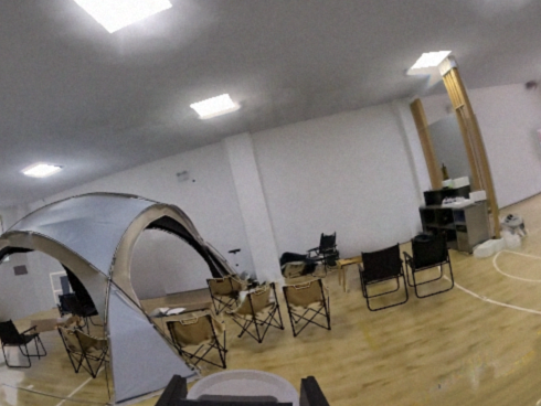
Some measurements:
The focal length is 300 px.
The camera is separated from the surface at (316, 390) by 0.127 m.
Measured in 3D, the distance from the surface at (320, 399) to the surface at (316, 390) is 0.009 m.
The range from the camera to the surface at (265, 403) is 0.058 m.
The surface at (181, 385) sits 0.127 m from the camera.
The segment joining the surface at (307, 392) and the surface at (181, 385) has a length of 0.064 m.
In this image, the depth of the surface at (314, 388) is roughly 0.128 m.
